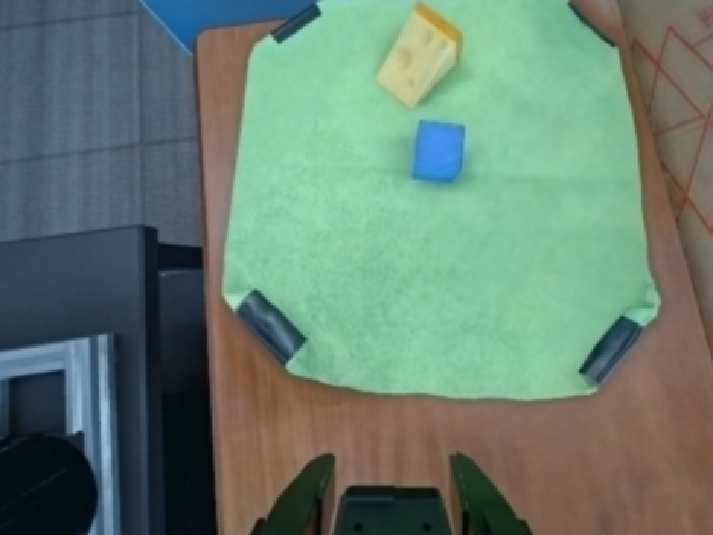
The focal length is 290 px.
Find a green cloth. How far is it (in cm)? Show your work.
Pixel: (366, 259)
Edges: (230, 215), (639, 181)
Apparent size = √((639 - 230)² + (215 - 181)²) = 410 px
True size ≈ 29.0 cm
Distance from the camera = focal length × true size / apparent size = 290 × 29.0 / 410 = 20.5 cm
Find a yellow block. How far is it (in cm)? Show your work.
Pixel: (402, 70)
Edges: (396, 40), (443, 76)
Apparent size = √((443 - 396)² + (76 - 40)²) = 59 px
True size ≈ 4.1 cm
Distance from the camera = focal length × true size / apparent size = 290 × 4.1 / 59 = 20.2 cm
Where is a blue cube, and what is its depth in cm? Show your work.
Pixel: (441, 162)
Edges: (435, 181), (441, 123)
Apparent size = √((441 - 435)² + (181 - 123)²) = 58 px
True size ≈ 3.7 cm
Distance from the camera = focal length × true size / apparent size = 290 × 3.7 / 58 = 18.5 cm
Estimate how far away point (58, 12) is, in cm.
102.3
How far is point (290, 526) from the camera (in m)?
0.09
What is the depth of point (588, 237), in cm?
19.9
